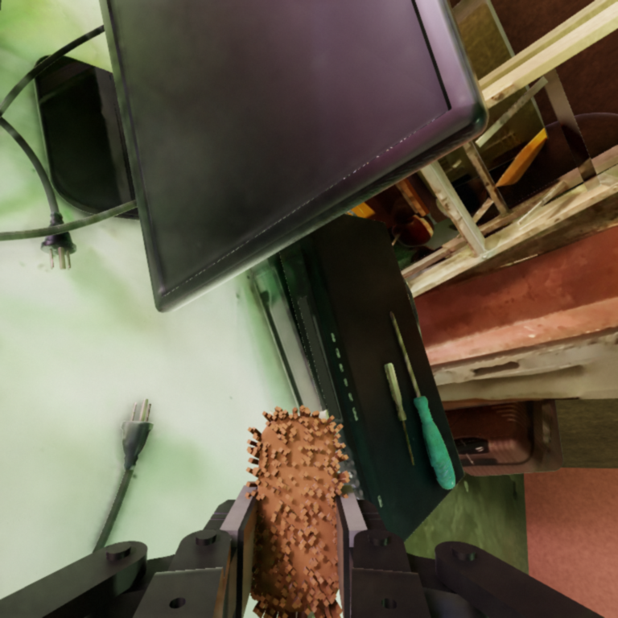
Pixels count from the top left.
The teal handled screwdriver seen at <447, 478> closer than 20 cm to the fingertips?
no
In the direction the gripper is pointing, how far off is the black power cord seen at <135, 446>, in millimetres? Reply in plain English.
Measured along the approach axis, the fingertips are short of the black power cord seen at <135, 446> by 190 mm.
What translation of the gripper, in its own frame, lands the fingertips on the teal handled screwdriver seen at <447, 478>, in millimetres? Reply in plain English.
The fingertips will meet the teal handled screwdriver seen at <447, 478> after a gripper-frame move of 190 mm to the right, 102 mm down and 365 mm forward.
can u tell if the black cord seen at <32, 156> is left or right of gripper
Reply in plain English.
With the gripper as reference, the black cord seen at <32, 156> sits to the left.
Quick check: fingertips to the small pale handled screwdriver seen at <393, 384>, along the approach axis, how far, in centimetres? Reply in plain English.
The forward distance from the fingertips along the approach axis to the small pale handled screwdriver seen at <393, 384> is 34.3 cm.
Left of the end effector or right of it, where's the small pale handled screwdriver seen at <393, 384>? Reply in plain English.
Compared with the jaws, the small pale handled screwdriver seen at <393, 384> is off to the right.
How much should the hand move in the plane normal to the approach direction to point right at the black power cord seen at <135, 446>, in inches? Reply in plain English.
The in-plane displacement from the gripper axis to the black power cord seen at <135, 446> amounts to 5.9 in to the left and 0.8 in down.
